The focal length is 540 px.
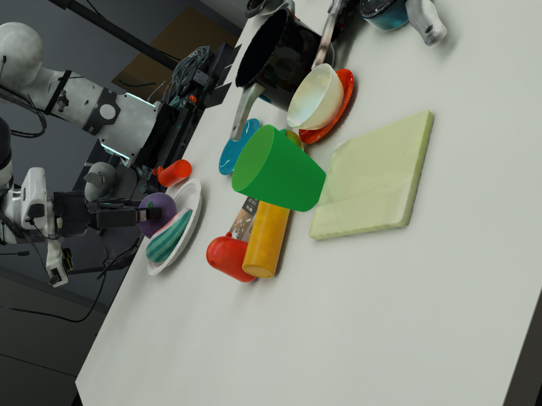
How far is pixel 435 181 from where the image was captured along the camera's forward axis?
0.425m

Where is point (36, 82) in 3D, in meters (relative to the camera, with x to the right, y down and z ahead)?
(-0.546, -0.281, 1.289)

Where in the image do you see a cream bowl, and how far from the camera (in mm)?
(311, 105), 656 mm

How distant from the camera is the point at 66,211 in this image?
2.846 ft

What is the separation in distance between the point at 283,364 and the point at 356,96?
30.0cm

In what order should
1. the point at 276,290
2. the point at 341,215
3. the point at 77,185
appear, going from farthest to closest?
1. the point at 77,185
2. the point at 276,290
3. the point at 341,215

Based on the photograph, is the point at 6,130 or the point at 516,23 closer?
the point at 516,23

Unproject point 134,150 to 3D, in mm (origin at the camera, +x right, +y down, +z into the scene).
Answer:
(-335, -128, 1344)

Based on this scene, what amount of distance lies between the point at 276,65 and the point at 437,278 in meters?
0.372

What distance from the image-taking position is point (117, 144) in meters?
1.337

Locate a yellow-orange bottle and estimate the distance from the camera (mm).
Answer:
(267, 244), 572 mm

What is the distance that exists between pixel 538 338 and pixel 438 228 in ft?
0.374

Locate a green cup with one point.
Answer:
(287, 184)

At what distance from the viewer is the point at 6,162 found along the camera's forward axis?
0.871m

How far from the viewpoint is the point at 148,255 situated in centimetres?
90.4

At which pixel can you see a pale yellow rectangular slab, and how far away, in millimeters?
[354,176], 514 millimeters

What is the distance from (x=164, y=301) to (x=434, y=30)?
22.23 inches

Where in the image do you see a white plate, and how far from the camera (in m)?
(185, 200), 0.972 m

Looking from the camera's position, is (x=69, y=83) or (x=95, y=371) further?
(x=69, y=83)

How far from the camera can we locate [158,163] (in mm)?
1307

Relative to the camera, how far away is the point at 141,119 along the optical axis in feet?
4.370

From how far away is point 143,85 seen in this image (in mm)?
1708
